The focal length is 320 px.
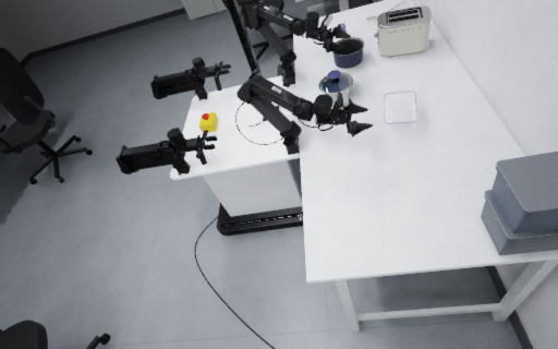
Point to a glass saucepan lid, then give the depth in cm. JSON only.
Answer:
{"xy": [339, 77], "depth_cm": 153.5}

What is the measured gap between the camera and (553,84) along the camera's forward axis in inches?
36.54

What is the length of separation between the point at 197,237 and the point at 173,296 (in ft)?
1.340

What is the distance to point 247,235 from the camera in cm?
211.2

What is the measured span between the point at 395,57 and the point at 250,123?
0.847 metres

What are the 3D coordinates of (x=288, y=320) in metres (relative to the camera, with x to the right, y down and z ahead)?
(0.050, 0.782, 1.701)

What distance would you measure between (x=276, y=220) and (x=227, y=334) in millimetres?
698

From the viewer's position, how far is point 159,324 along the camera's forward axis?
6.147ft

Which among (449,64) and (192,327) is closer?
(449,64)

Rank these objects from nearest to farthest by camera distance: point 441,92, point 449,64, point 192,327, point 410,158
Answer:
point 410,158
point 441,92
point 449,64
point 192,327

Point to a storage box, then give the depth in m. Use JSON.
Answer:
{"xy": [549, 221], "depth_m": 0.783}

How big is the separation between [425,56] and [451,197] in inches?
34.69

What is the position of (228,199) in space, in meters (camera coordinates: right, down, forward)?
(-0.308, 0.149, 1.921)

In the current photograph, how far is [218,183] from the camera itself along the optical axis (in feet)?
5.935

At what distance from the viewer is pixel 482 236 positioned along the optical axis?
98.3 cm

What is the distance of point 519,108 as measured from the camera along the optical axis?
111.4 centimetres

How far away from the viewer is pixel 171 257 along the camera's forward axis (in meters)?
2.155

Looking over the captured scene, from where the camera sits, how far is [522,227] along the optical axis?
80.3 centimetres

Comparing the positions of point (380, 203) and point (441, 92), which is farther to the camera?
point (441, 92)
